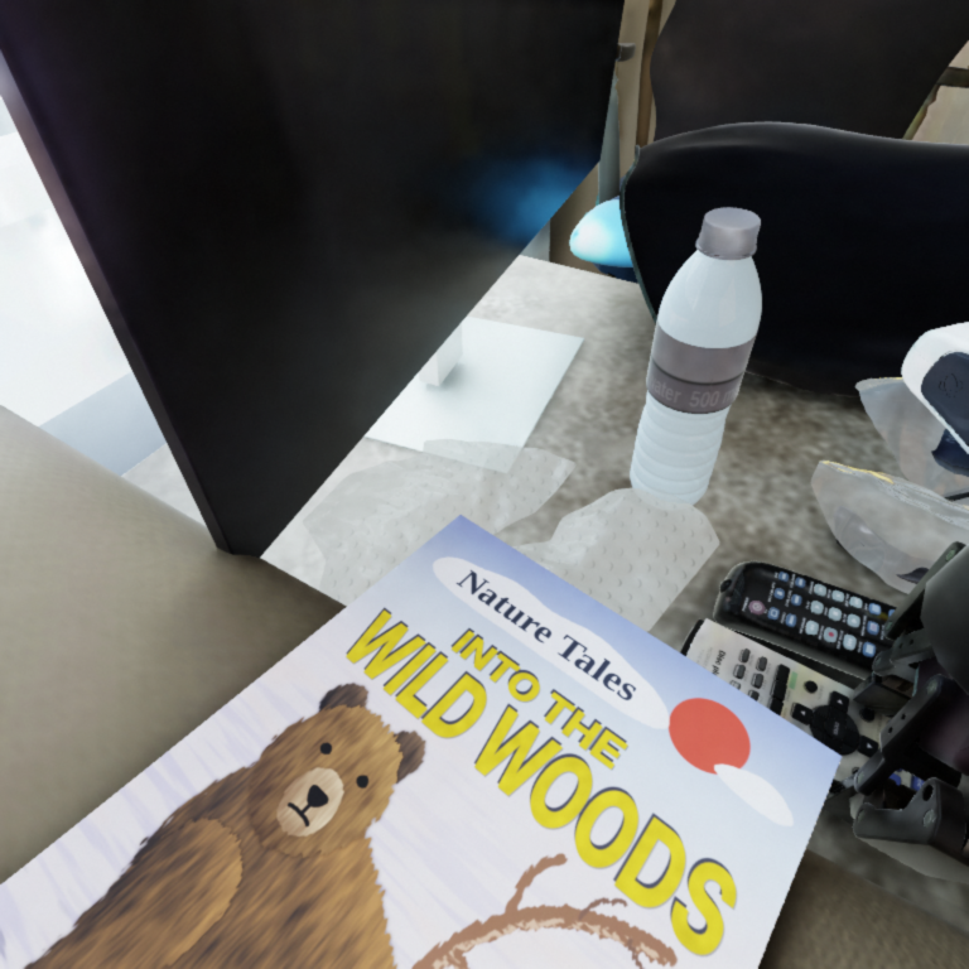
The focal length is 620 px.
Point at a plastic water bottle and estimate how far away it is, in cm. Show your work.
Location: (683, 358)
Edges: (648, 366), (740, 385)
Size in pixels = √((740 − 648)² + (385 − 366)²) = 94 px
True size ≈ 5.3 cm
Depth = focal length × true size ÷ size in pixels = 620 × 5.3 ÷ 94 = 35.0 cm
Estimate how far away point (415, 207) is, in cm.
32.2
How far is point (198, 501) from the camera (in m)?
0.248
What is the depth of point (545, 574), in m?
0.233
